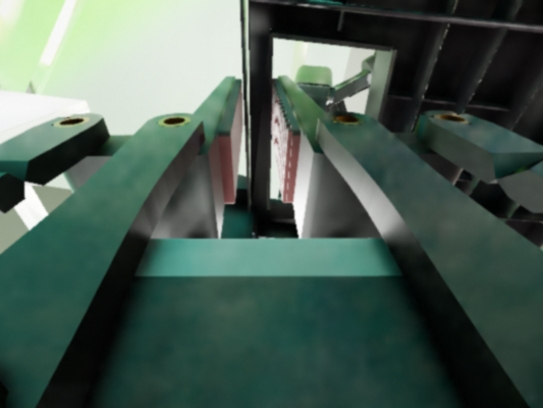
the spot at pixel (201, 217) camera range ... 2 inches
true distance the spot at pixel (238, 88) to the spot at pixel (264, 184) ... 2 inches
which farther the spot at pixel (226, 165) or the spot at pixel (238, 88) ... the spot at pixel (238, 88)
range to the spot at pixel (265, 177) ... 5 inches
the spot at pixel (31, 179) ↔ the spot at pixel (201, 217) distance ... 1 inch
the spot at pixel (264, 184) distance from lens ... 5 inches
